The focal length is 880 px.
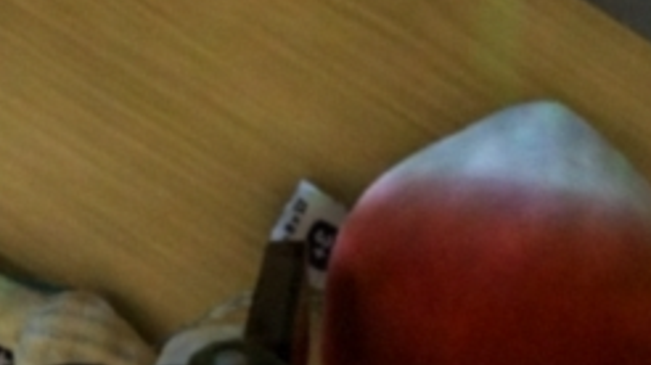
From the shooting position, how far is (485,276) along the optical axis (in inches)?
5.33

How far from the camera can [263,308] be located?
133mm

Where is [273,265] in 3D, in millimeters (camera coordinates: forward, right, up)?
(145, -8, -14)

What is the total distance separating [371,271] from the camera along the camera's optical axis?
14.7cm

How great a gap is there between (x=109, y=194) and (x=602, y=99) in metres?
0.11

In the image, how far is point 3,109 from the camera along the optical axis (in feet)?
0.66

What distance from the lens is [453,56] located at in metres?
0.20

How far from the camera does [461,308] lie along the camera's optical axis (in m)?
0.14

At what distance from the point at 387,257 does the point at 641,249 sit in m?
0.04

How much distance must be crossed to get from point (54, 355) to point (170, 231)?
1.44 inches

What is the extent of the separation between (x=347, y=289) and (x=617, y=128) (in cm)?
8.4

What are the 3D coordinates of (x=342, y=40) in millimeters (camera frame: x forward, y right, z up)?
(198, 4, 32)

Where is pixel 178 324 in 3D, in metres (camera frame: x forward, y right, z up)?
(0.204, -0.034, -0.032)

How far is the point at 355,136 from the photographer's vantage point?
0.656 feet

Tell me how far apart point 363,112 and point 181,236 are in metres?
0.05

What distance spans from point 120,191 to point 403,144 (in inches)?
2.57

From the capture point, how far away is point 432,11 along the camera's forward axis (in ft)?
0.65

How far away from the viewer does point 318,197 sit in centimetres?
19.5
